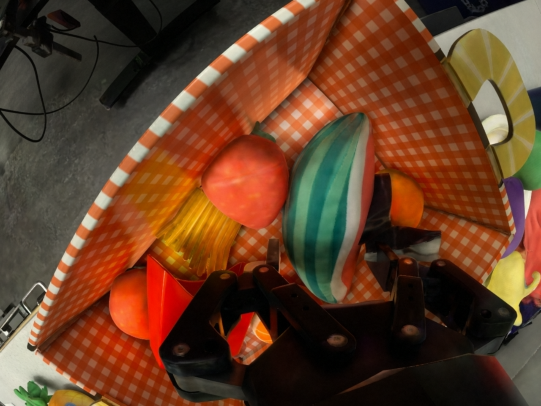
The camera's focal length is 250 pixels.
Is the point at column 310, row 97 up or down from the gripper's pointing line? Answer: Up
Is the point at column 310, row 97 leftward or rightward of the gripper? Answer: Left
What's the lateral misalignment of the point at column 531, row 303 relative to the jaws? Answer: Right: 41.2 cm
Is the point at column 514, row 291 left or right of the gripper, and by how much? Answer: Right: 26.8 cm
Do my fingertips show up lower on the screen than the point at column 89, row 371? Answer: No
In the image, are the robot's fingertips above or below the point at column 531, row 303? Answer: Above
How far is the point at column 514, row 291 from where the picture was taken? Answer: ~19.6 cm
